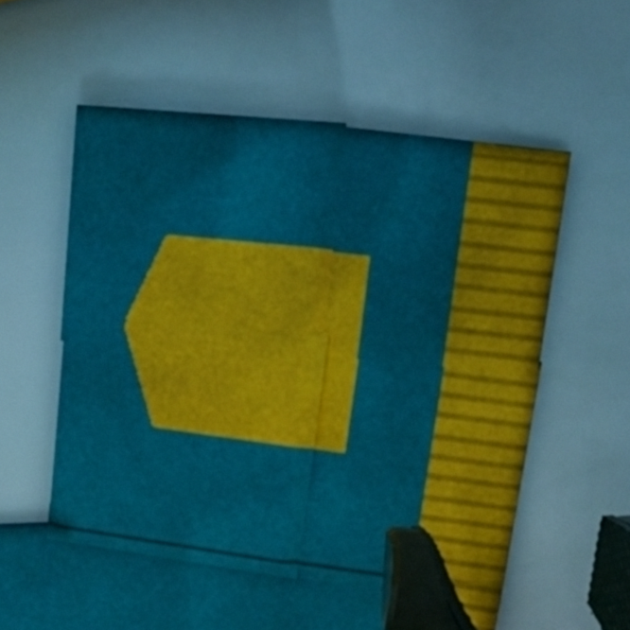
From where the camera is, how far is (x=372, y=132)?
20.9cm

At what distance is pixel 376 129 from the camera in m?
0.22

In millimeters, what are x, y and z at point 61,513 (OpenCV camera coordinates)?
(-89, 70, 208)

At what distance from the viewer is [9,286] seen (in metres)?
0.22

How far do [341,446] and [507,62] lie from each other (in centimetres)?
13.7

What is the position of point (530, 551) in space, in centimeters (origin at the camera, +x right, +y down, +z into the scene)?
(7.4, 8.3, 21.2)

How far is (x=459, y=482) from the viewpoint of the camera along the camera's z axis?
208mm

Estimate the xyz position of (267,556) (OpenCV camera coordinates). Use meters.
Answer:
(-0.016, 0.083, 0.204)

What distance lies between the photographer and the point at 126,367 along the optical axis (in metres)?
0.21

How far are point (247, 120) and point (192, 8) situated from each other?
0.05m

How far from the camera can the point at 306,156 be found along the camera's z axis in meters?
0.21

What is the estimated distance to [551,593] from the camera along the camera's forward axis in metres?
0.21

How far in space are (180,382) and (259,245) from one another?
0.05 m

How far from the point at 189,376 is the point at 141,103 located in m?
0.10

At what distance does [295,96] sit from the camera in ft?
0.73

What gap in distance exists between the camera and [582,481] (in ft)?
0.70

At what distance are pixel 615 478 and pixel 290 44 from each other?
183 millimetres
